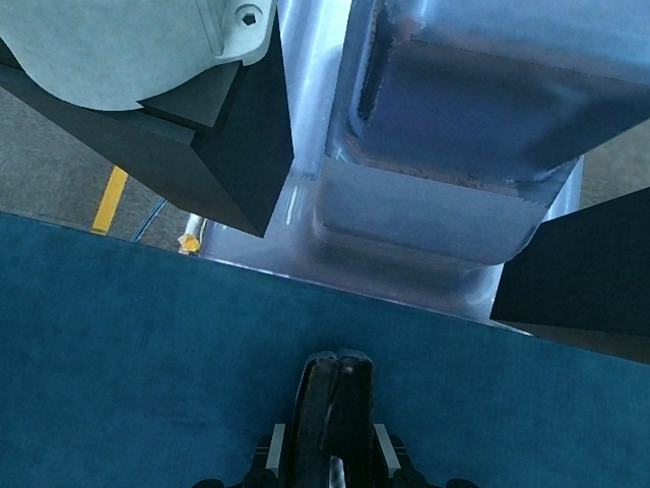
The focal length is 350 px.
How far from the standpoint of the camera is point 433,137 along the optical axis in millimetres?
311

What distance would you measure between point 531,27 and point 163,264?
0.246 meters

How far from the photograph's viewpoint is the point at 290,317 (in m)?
0.194

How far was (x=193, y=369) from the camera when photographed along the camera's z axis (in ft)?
0.614

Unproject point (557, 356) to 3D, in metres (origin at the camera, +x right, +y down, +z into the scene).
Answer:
(0.127, 0.061, 0.197)

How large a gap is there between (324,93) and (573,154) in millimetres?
411

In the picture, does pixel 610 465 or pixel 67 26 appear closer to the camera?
pixel 67 26

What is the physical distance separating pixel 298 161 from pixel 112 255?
419 mm

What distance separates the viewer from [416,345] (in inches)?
7.66

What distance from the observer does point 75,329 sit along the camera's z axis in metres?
0.188

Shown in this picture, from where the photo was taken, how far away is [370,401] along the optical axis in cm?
15.9

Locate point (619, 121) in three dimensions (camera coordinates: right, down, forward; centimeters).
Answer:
(19.7, -8.2, 24.3)

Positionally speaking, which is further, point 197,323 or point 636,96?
point 636,96

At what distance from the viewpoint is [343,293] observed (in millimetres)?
197

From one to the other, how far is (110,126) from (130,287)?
0.372 ft

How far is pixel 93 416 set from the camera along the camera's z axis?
18.1cm

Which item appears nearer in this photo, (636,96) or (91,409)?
(91,409)
